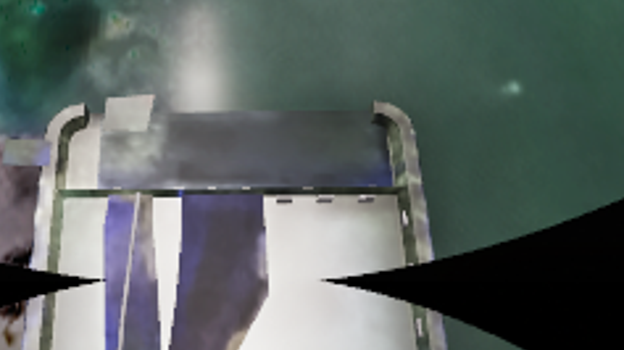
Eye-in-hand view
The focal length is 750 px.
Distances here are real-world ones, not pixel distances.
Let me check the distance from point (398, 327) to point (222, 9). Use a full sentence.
Measured point to point, point (398, 327) and point (222, 9) are 8.5 cm apart.
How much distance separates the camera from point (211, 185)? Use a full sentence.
From the viewpoint of this photo, point (211, 185) is 14.9 cm away.
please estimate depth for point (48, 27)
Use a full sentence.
In camera coordinates, point (48, 27) has a depth of 17.0 cm.
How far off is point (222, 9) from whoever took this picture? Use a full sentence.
From the look of it, point (222, 9) is 17.7 cm from the camera.
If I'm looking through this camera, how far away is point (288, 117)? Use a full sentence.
Point (288, 117) is at a depth of 15.8 cm.
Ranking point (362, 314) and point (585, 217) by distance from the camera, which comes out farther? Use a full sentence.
Checking point (362, 314) against point (585, 217), the farther from the camera turns out to be point (362, 314).
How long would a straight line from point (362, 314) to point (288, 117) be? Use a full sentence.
In the real scene, point (362, 314) and point (288, 117) are separated by 4.4 cm, point to point.
